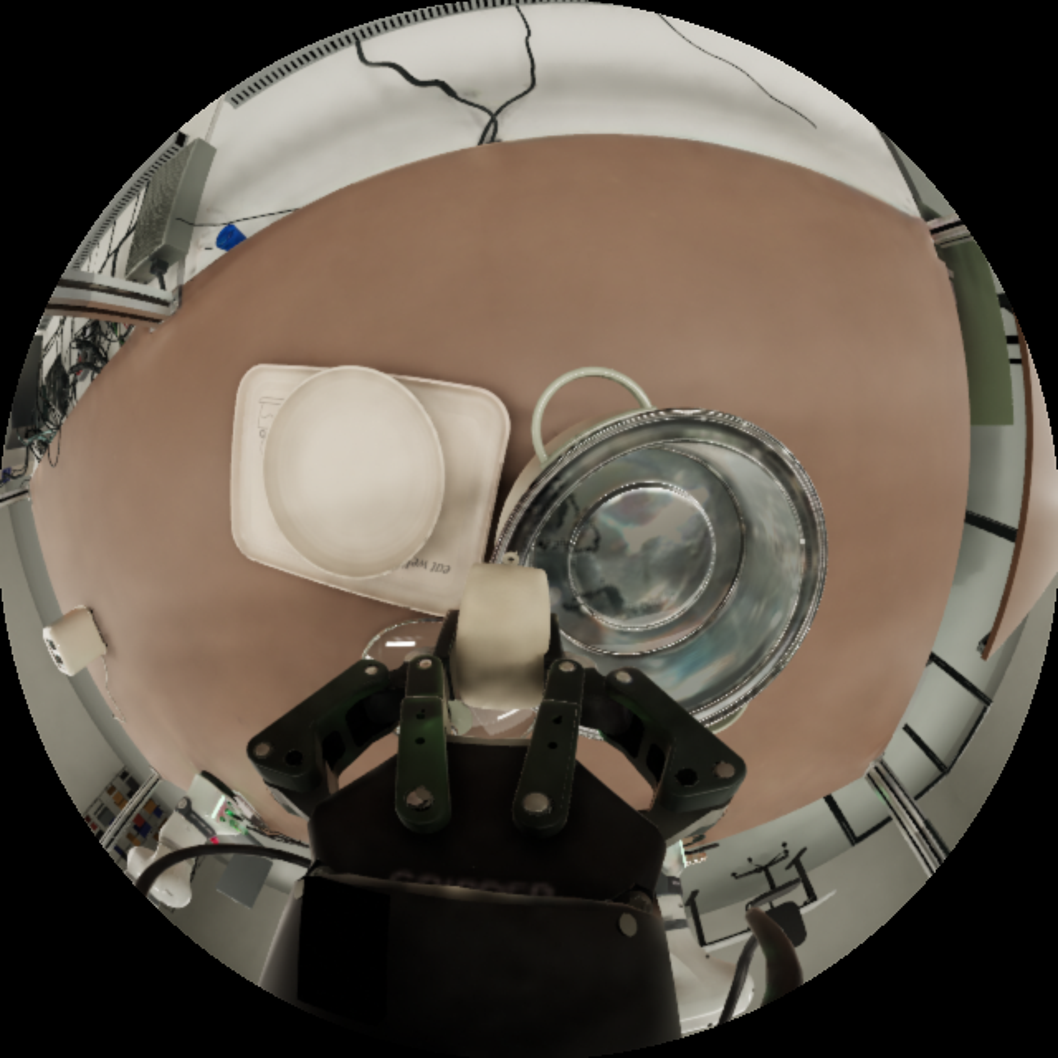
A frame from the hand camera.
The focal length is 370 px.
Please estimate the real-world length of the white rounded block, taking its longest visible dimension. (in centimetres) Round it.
6 cm
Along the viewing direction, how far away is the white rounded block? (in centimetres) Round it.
13 cm
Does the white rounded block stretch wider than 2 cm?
yes
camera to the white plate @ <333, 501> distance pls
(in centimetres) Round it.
33 cm
